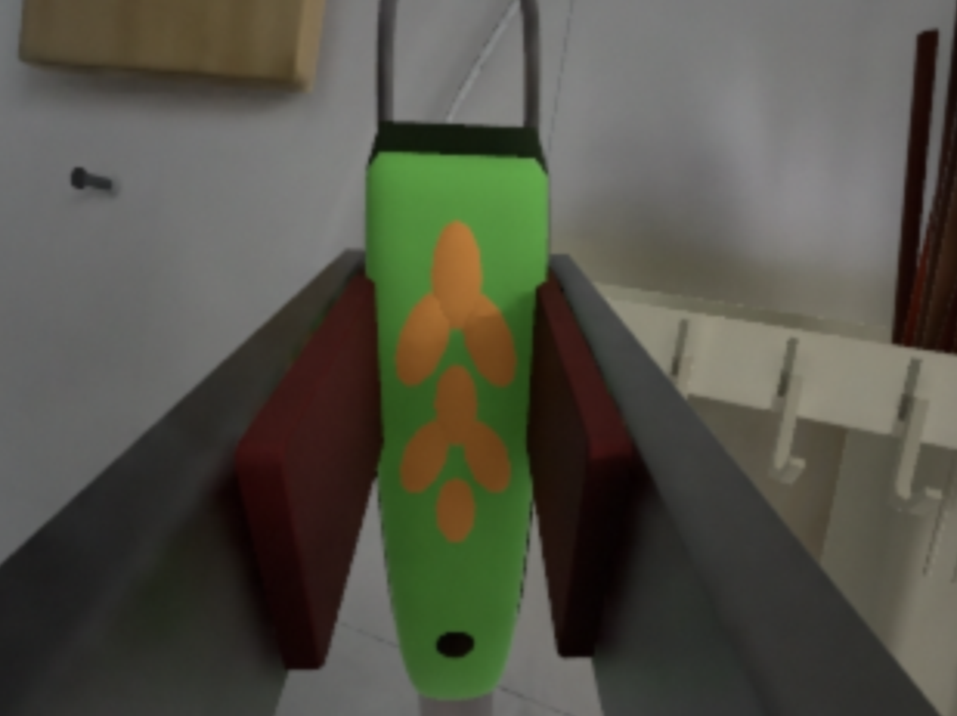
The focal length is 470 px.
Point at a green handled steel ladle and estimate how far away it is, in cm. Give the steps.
Position in the image: (438, 485)
Edge pixels: (380, 409), (526, 409)
Span in the image = 526 - 380 = 146 px
Physical span ~ 1.9 cm
Depth = focal length * physical span / span in the image = 470 * 1.9 / 146 = 6.1 cm
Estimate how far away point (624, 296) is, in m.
0.255
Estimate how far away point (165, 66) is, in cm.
31.7
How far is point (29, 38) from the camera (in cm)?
34.6
